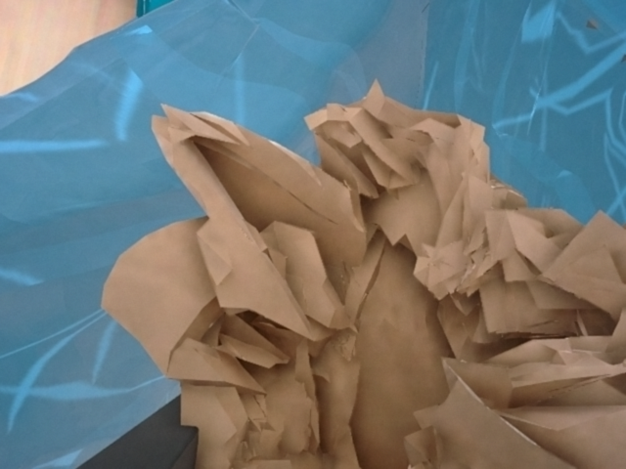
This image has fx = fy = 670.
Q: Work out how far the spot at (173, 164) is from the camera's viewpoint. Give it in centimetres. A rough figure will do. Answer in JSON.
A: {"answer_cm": 8}
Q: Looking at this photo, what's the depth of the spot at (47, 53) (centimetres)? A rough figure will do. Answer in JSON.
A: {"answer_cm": 37}
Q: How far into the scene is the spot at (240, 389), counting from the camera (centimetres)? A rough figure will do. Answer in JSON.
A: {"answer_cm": 9}
